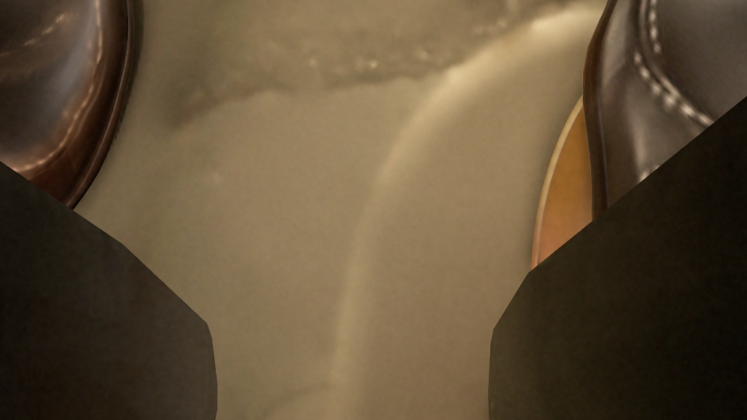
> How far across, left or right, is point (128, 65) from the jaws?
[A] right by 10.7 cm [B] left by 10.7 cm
[B]
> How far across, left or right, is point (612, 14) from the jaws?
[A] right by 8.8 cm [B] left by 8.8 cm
[A]
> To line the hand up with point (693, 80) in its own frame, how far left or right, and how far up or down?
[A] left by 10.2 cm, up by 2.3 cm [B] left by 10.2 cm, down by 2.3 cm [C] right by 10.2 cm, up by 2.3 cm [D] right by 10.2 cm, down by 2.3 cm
[D]
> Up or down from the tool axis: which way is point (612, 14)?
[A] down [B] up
[A]
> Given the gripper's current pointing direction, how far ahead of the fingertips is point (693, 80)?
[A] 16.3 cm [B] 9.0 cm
[A]
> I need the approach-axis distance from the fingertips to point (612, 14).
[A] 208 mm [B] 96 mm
[A]
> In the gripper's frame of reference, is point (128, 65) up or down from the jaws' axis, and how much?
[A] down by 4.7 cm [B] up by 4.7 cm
[A]
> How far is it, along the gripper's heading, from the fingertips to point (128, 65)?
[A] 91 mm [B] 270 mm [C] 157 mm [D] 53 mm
[B]
